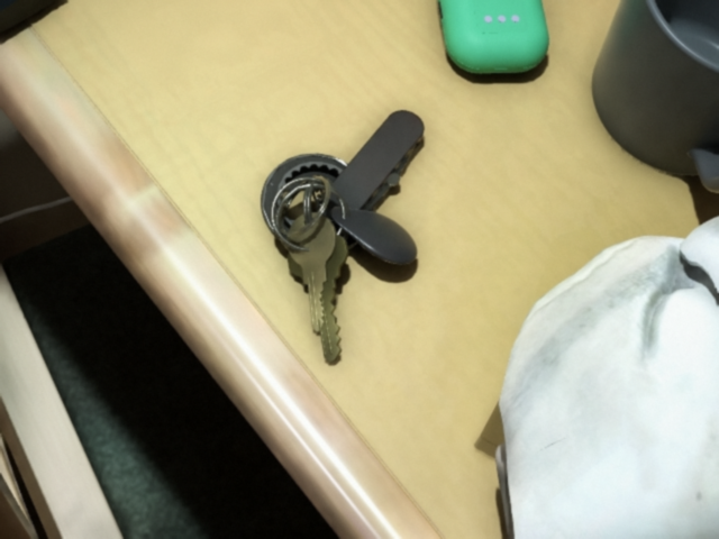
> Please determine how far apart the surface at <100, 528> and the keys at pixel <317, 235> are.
Somewhere around 35.7 centimeters.
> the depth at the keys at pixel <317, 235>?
The camera is 67.0 centimeters from the keys at pixel <317, 235>.
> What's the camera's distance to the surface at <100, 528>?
Around 96.2 centimeters.
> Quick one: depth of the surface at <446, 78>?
Looks like 73.3 centimeters.
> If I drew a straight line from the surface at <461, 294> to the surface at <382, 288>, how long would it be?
Close to 3.2 centimeters.
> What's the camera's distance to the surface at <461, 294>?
It's about 69.0 centimeters away.
